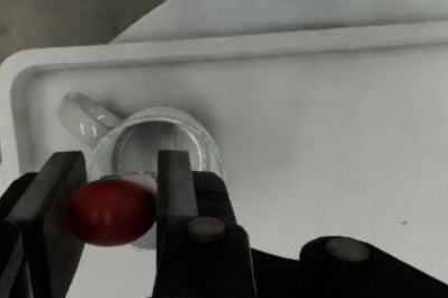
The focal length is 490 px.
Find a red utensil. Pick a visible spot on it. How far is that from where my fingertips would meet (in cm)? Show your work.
Where the fingertips would meet: pixel (123, 191), depth ≈ 11.6 cm
Red utensil: pixel (126, 217), depth ≈ 8.4 cm
Ahead = object depth - fingertip depth = 8.4 - 11.6 = -3.2 cm
Right of the fingertips ≈ 0.4 cm
Down from the fingertips ≈ 0.2 cm
Straight-line distance = sqrt(ahead^2 + right^2 + down^2) = sqrt((-3.2)^2 + 0.4^2 + 0.2^2) = 3.2 cm
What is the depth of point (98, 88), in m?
0.366
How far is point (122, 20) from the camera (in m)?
1.070
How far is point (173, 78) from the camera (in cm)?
36.4
